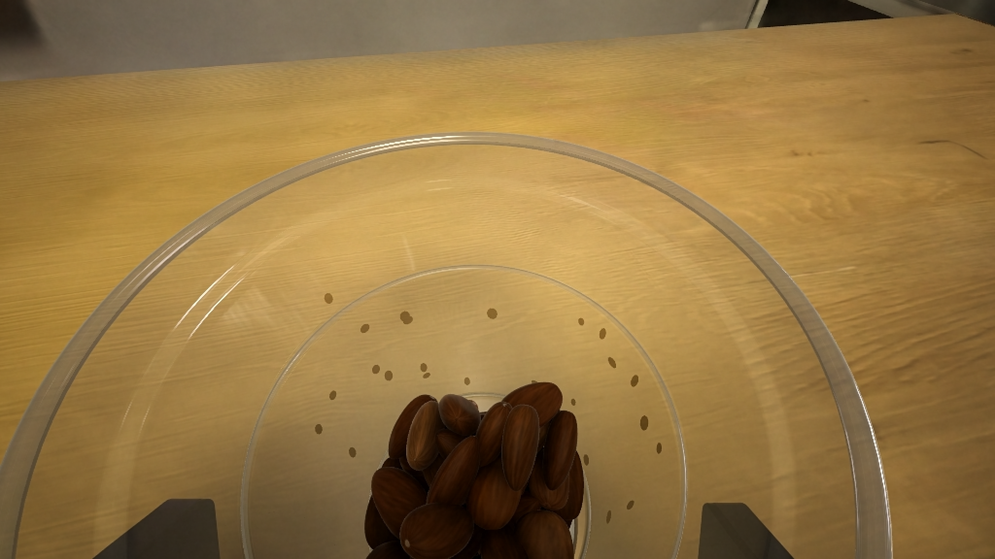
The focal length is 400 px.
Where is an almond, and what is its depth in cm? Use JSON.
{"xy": [494, 482], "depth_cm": 10.6}
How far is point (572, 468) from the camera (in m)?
0.126
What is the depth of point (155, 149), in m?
0.307
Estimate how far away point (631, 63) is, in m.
0.413
